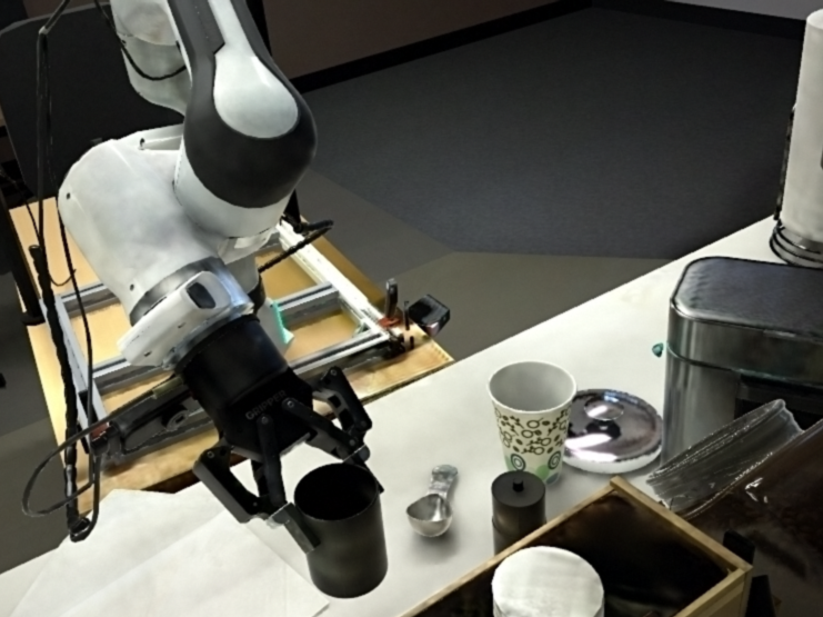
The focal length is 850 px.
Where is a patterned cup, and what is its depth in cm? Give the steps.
Position in the image: (535, 431)
Opposite edges: (495, 414), (567, 428)
Apparent size = sqrt((567 - 495)**2 + (428 - 414)**2) = 73 px
Actual size ~ 7.3 cm
Distance = focal length * actual size / apparent size = 850 * 7.3 / 73 = 85.0 cm
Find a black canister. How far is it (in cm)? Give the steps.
Position in the image: (327, 505)
Opposite edges: (332, 463), (351, 597)
Apparent size = sqrt((351 - 332)**2 + (597 - 463)**2) = 135 px
Actual size ~ 10.2 cm
Distance = focal length * actual size / apparent size = 850 * 10.2 / 135 = 64.2 cm
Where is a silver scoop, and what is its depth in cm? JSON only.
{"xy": [432, 507], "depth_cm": 88.1}
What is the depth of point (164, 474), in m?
1.213
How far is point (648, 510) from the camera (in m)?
0.589
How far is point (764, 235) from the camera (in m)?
1.276
